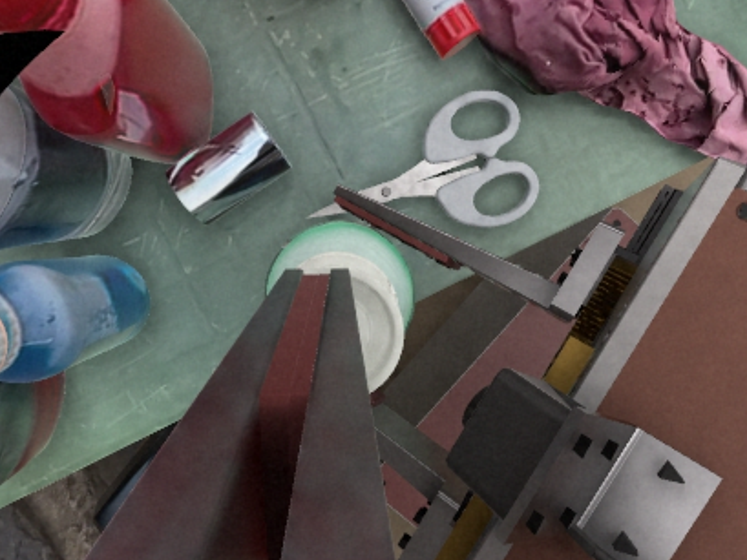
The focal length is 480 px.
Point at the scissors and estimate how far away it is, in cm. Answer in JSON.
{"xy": [457, 150], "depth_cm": 26.5}
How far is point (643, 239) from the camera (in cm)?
13.6
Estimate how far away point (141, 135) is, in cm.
19.4
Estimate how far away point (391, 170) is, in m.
0.274
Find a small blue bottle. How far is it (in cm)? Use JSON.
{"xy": [63, 307], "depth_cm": 20.0}
